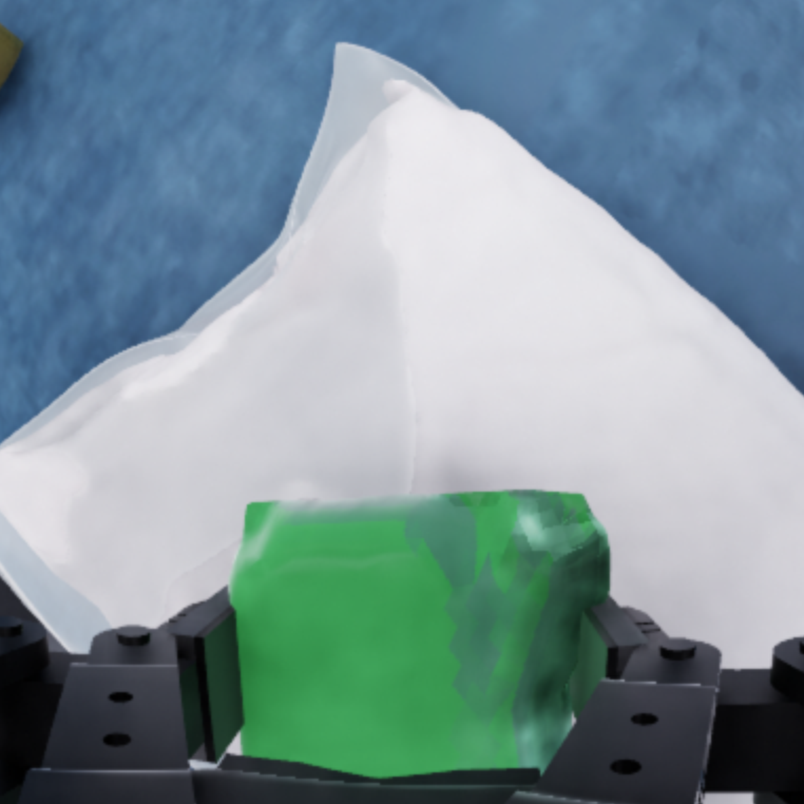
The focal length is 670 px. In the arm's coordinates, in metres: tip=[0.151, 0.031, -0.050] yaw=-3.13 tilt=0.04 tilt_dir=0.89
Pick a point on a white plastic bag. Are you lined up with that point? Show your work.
White plastic bag: at (252, 408)
Spot straight below the gripper: (424, 601)
Offset right in the picture ~ -0.037 m
Offset up in the picture ~ 0.043 m
Picture right, in the arm's axes = (cos(yaw), sin(yaw)) = (cos(-3.13), sin(-3.13)) = (-1.000, -0.012)
Picture up, in the arm's axes = (-sin(yaw), cos(yaw)) = (0.012, -1.000)
Move = offset right * picture right + offset up * picture up = -0.037 * (-1.000, -0.012) + 0.043 * (0.012, -1.000) = (0.038, -0.043) m
New position = tip + move = (0.151, 0.031) + (0.038, -0.043) = (0.189, -0.012) m
Distance to move = sqrt(0.038**2 + (-0.043)**2) = 0.057 m
Lined up (within 0.02 m)? 0.057 >= 0.02, so no
